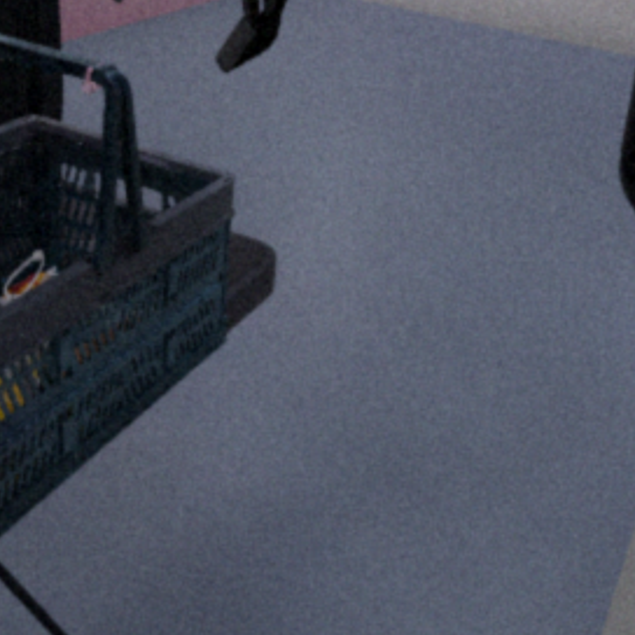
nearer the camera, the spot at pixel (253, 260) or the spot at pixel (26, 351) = spot at pixel (26, 351)
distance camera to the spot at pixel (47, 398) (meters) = 0.60
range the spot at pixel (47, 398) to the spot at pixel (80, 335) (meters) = 0.04
